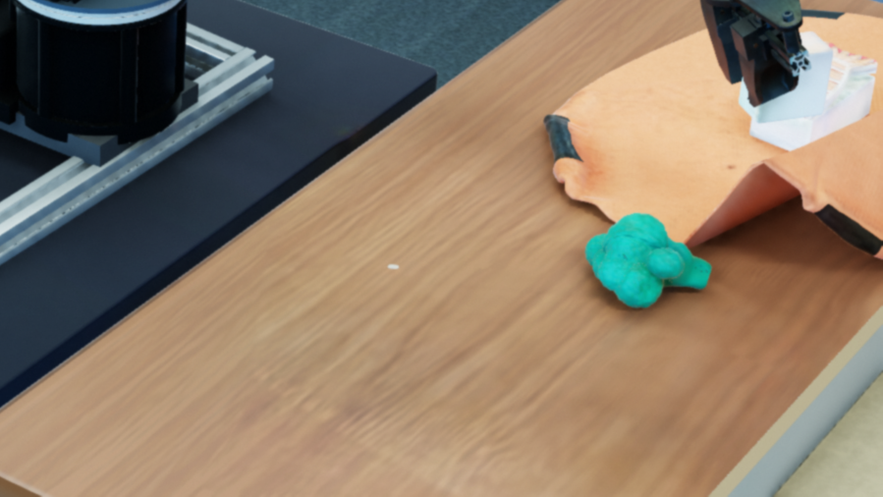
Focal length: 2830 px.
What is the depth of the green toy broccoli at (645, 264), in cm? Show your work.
Actual size ≈ 3.9 cm
Opposite edges: (617, 297), (669, 238)
Size in pixels = √((669 − 617)² + (297 − 238)²) = 79 px
Distance from the camera = focal length × actual size ÷ size in pixels = 2830 × 3.9 ÷ 79 = 139.7 cm
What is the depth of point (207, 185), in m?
1.489
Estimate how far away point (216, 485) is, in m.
1.188
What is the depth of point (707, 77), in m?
1.522
